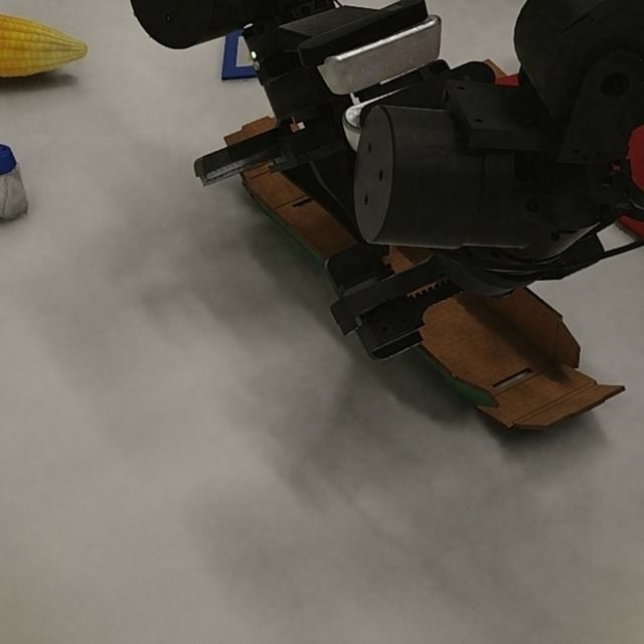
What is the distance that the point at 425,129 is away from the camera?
70.2 centimetres

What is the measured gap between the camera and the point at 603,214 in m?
0.731

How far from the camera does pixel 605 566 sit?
76.4cm

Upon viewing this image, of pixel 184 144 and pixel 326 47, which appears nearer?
pixel 326 47

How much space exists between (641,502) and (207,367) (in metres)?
0.257

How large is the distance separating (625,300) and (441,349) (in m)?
0.113

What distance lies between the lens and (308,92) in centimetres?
91.8

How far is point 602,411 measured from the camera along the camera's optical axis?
33.36 inches

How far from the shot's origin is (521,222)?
714 millimetres

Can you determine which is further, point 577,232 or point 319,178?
point 319,178

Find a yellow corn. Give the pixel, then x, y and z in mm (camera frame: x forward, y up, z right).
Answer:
(26,46), at (1151, 198, -212)

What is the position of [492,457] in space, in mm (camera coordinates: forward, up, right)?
(828, -70, 88)

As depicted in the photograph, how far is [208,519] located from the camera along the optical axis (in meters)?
0.813

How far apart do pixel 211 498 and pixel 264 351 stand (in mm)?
117

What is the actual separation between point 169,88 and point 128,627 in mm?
498

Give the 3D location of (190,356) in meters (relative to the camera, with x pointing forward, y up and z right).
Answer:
(0.915, -0.020, -0.075)

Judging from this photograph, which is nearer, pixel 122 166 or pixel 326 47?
pixel 326 47

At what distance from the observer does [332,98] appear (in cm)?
91.5
